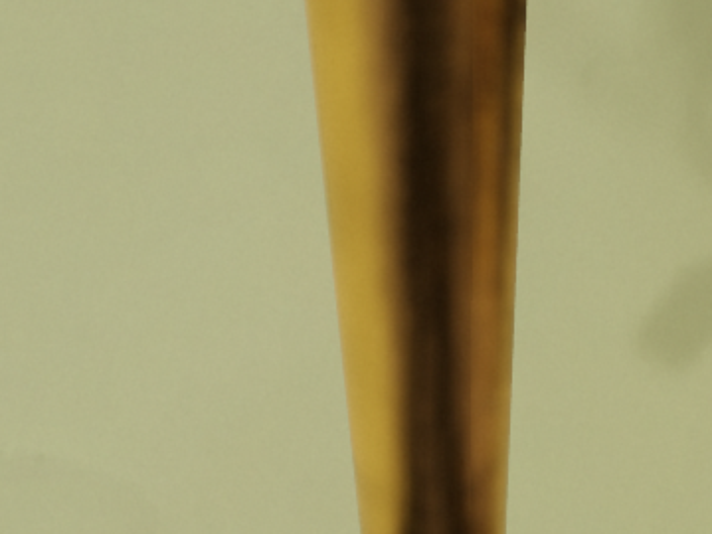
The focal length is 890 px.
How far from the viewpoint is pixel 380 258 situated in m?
0.053

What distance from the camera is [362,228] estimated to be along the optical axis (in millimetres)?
53

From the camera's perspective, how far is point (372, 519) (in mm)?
69

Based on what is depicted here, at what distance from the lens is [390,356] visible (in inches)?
2.27

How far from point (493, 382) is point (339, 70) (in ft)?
0.079

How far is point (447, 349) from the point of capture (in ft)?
0.186

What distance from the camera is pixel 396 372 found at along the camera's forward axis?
5.8 centimetres

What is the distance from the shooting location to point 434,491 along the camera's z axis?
0.209 feet

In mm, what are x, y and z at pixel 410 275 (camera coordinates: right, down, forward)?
(3, 1, 53)

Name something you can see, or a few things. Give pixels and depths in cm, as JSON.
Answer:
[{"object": "brass torch nozzle", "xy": [432, 428], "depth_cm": 6.0}]

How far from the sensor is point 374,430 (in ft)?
0.205

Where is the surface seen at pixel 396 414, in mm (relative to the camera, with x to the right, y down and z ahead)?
(3, 10, 60)
